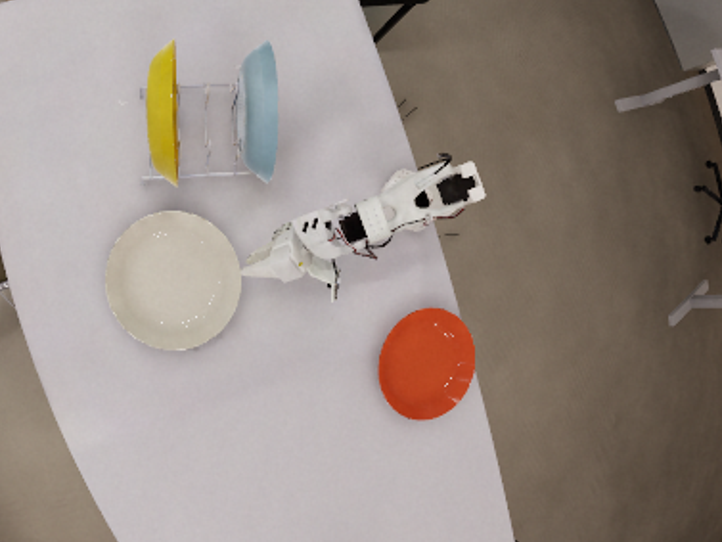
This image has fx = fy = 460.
Estimate the real-world distance between the yellow plate at [154, 102] and the cream plate at [175, 267]. Roughly 26.4 cm in a straight line.
Which of the blue plate at [257, 146] and the yellow plate at [154, 102] is at the greater distance from the camera? The blue plate is the farther one.
What's the distance to the cream plate at [175, 267] from the camera position? I'd estimate 65.2 cm.
Q: distance between the blue plate at [257, 146] and the orange plate at [428, 341]? It comes to 46.4 cm.
Pixel [219, 81] closer than pixel [498, 71]? Yes or no? Yes
How far does the orange plate at [428, 341] lie from the point of view of this shot? Looks like 82.3 cm.
Work out how far pixel [370, 12] is from pixel [498, 71]. My estimate is 63.9 cm.
I need to know: is pixel [370, 12] nearer the camera than pixel [307, 316] is? Yes or no? No
